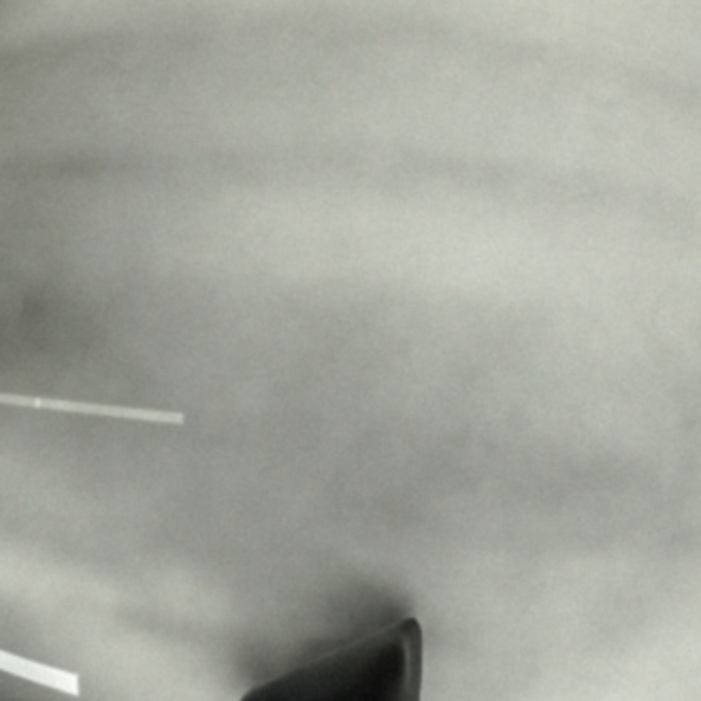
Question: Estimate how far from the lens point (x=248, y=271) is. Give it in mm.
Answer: It's roughly 145 mm from the lens.

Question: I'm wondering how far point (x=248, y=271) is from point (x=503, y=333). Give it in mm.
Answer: It's about 73 mm.

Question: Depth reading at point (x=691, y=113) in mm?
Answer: I'd estimate 153 mm.

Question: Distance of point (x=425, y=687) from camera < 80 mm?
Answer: No.

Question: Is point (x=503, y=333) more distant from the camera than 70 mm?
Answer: Yes.

